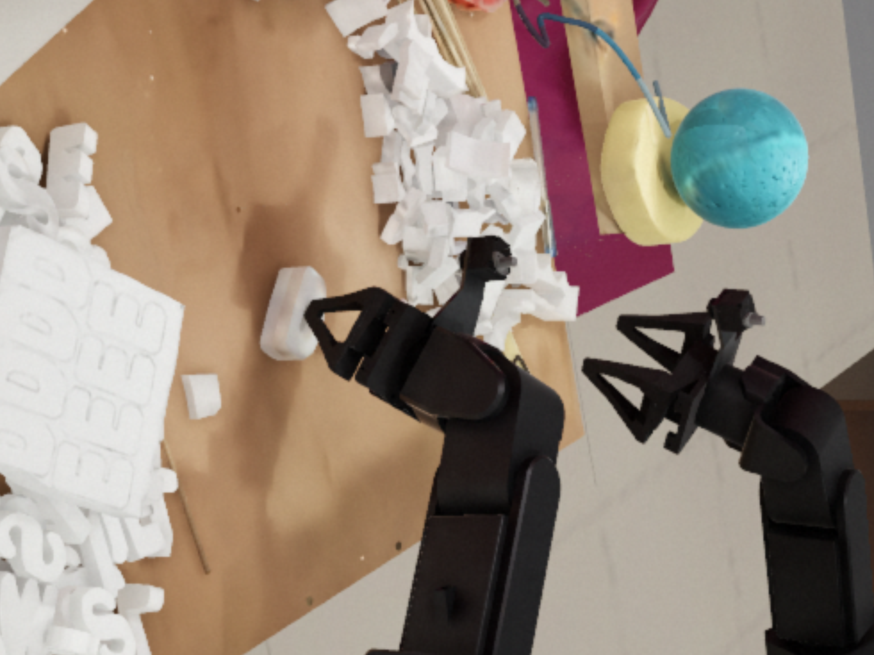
[INFO] the turquoise ball grip opening: 3 inches
